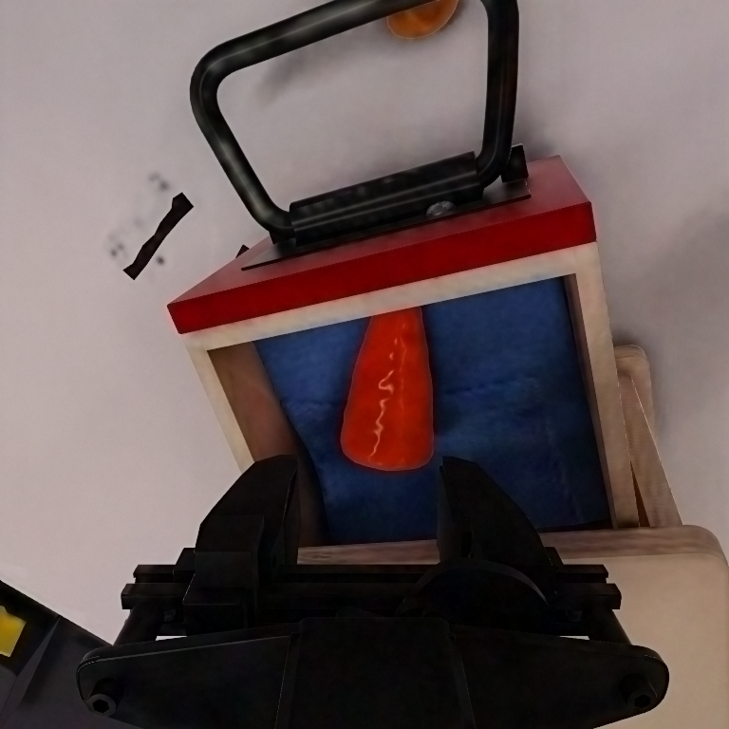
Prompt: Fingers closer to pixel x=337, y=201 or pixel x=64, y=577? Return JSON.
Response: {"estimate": "pixel x=337, y=201"}

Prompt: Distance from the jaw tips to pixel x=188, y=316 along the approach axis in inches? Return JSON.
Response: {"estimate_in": 0.6}

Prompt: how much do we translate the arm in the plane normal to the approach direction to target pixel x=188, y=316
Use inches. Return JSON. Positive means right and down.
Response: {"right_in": -2.0, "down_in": -1.9}

